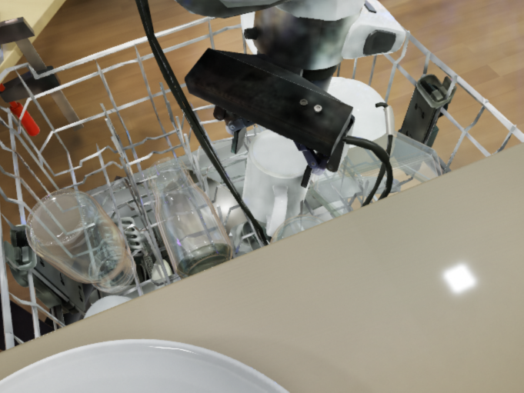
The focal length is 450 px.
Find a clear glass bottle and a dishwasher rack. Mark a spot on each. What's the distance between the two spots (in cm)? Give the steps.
Clear glass bottle: pixel (85, 239), depth ≈ 43.3 cm
Dishwasher rack: pixel (28, 272), depth ≈ 45.1 cm
Offset across the image ≈ 7.3 cm
Depth offset = 45.1 - 43.3 = 1.8 cm
Distance = √(offset across the image² + depth offset²) = √(7.3² + 1.8²) = 7.5 cm
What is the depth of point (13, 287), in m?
1.232
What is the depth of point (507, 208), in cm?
24.3
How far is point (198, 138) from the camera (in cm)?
36.0
